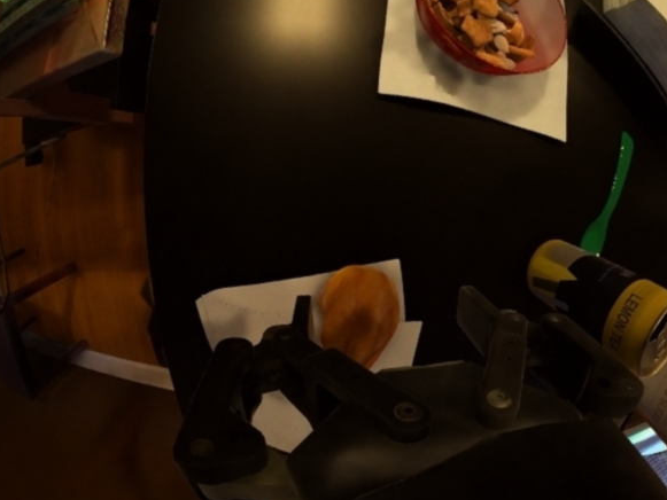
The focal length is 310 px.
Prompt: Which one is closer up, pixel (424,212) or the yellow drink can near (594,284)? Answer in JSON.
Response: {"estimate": "yellow drink can near (594,284)"}

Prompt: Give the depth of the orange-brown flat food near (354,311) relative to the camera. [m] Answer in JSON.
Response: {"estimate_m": 0.230}

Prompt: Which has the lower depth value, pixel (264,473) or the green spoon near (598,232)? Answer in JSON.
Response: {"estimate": "pixel (264,473)"}

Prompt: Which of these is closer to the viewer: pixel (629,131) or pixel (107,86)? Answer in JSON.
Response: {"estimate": "pixel (629,131)"}

